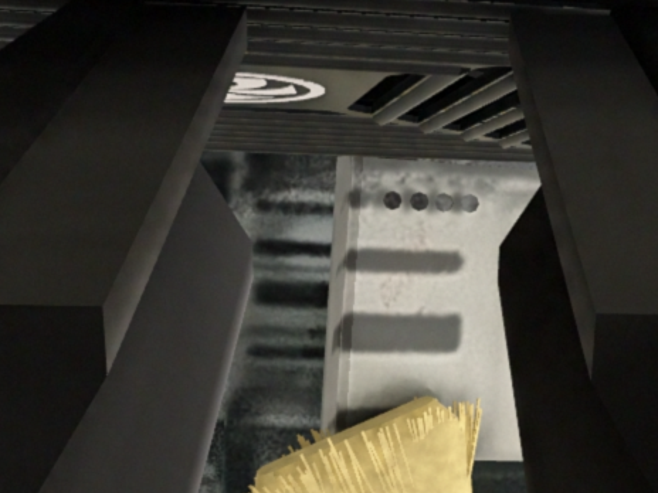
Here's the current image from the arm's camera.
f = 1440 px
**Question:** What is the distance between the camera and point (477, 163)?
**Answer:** 437mm.

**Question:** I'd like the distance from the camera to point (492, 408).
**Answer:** 283mm.

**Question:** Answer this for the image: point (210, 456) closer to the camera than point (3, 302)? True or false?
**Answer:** False.

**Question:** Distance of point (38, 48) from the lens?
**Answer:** 91mm.

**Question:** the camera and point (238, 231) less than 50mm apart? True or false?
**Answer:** False.

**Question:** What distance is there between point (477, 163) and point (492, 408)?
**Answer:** 165mm.

